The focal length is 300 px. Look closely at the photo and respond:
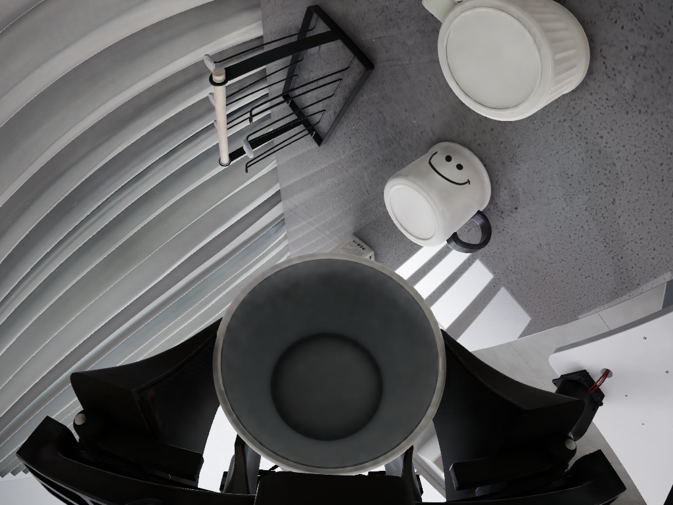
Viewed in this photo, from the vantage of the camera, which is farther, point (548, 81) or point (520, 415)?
point (548, 81)

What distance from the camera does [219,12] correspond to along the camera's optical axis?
0.398m

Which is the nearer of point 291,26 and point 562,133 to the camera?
point 562,133

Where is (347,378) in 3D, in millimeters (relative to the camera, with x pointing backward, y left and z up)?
(-179, -7, -79)

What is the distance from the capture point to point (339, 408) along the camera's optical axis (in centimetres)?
16.9

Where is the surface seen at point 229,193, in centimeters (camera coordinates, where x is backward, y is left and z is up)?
(-73.5, 27.5, 15.1)

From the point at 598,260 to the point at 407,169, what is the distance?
8.54 inches

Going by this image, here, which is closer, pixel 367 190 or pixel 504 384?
pixel 504 384

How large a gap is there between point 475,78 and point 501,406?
0.166m

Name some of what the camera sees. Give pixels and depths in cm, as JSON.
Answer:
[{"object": "black cup rack", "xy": [215, 79], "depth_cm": 25.6}, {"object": "white cup", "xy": [478, 59], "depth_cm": 13.3}]

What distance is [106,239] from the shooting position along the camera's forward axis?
1.739 ft

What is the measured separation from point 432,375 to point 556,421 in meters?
0.050

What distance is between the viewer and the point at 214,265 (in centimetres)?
95.8

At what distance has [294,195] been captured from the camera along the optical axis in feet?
2.756

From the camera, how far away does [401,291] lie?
115 mm

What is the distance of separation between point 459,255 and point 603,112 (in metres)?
0.283

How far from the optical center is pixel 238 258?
1082mm

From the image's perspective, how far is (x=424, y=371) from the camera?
10.8 centimetres
